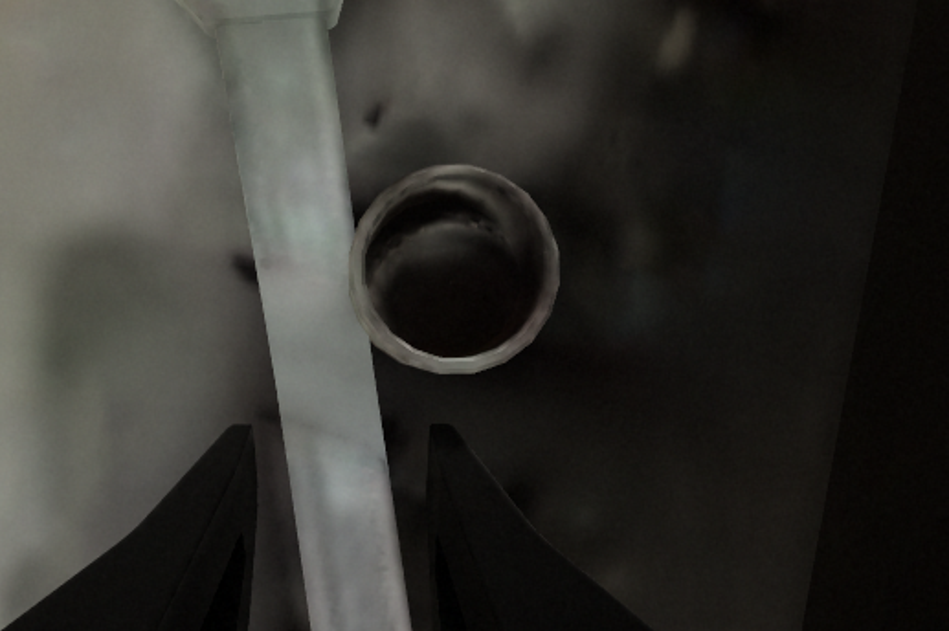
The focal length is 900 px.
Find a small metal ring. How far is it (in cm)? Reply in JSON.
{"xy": [463, 283], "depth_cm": 12.9}
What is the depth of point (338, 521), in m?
0.12
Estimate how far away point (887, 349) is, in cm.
12.2
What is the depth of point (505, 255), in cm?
13.0
